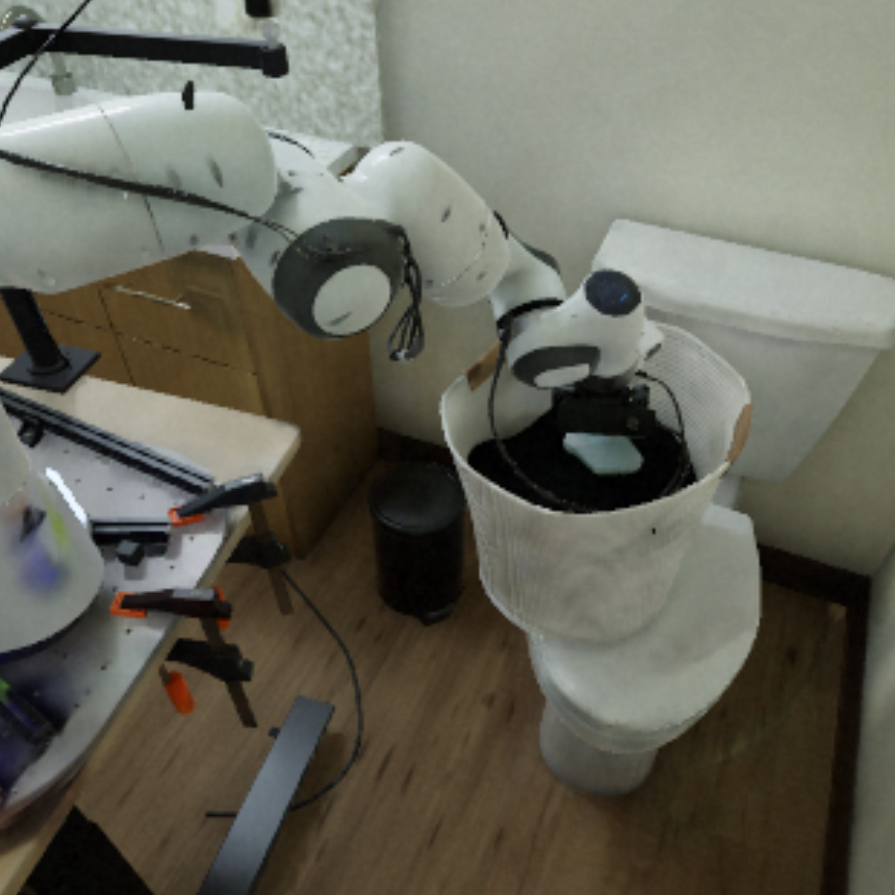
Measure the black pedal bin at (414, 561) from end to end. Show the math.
True size ~ 34.7 cm
Endpoints: (417, 462), (417, 617)
Size in the image = 617 - 462 = 155 px
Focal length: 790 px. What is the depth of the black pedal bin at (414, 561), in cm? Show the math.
Distance from the camera = focal length * true size / size in the image = 790 * 34.7 / 155 = 176.9 cm
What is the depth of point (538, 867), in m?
1.40
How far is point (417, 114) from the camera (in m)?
1.42
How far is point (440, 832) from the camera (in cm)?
143.5
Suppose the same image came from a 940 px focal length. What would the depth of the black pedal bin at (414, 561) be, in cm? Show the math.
Distance from the camera = focal length * true size / size in the image = 940 * 34.7 / 155 = 210.4 cm
